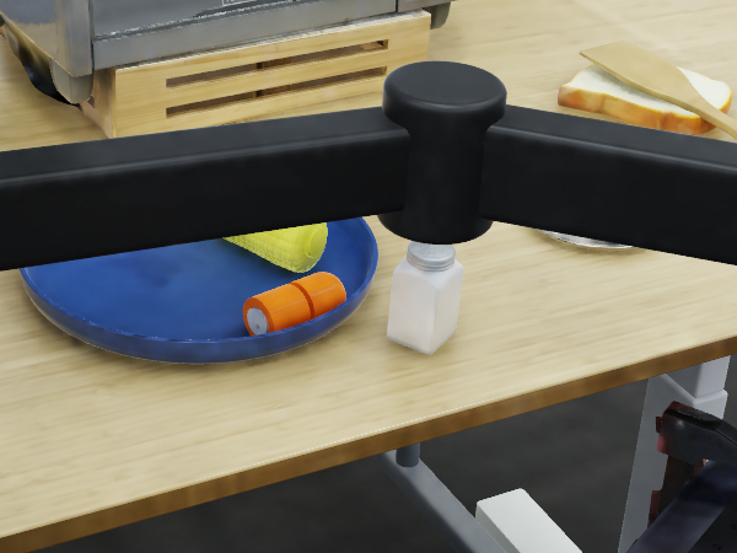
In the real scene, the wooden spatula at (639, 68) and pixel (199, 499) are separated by 651 mm, point to point.
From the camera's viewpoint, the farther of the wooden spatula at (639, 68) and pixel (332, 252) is the wooden spatula at (639, 68).
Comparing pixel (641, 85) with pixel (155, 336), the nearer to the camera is pixel (155, 336).
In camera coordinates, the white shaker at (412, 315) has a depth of 969 mm.
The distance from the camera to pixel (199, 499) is 864 mm.
